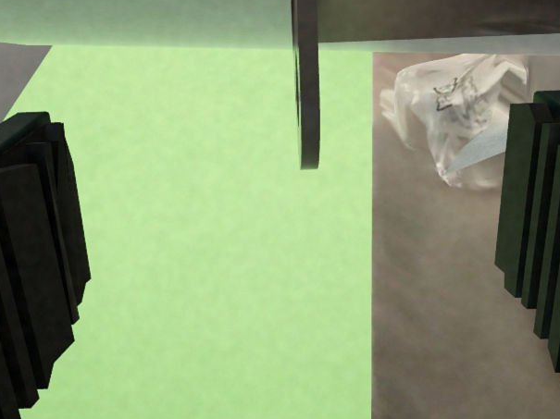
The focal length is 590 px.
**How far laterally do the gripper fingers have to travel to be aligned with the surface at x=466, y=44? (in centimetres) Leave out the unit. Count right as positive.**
4.7

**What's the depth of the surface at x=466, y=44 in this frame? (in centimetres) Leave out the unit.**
15.7

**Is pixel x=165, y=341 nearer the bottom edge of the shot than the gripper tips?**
yes

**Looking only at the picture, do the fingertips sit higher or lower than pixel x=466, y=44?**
lower

